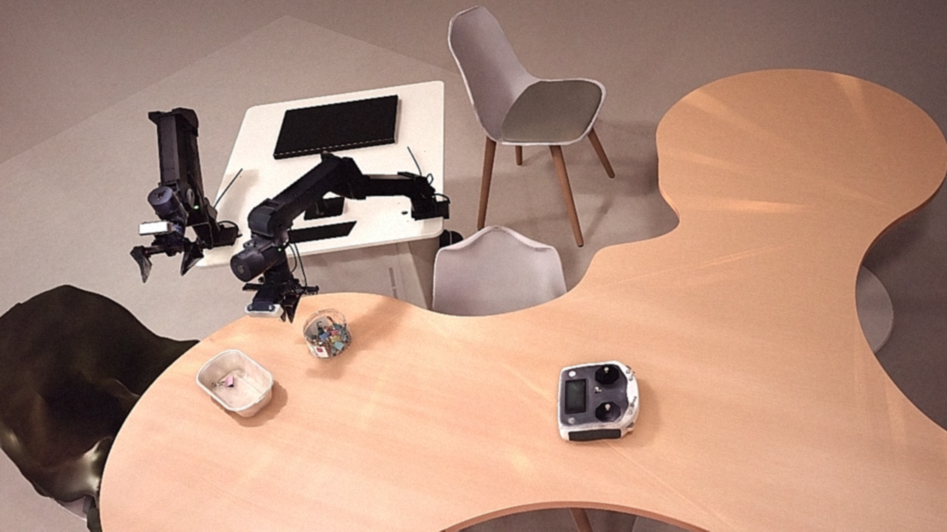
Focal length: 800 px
- the beige open container located at (252, 378) measured width (m): 0.12
- the beige open container located at (252, 378) compared to the black rectangular slab, nearer: beige open container
- true distance the black rectangular slab located at (327, 118) to the beige open container located at (252, 378) (m): 1.05
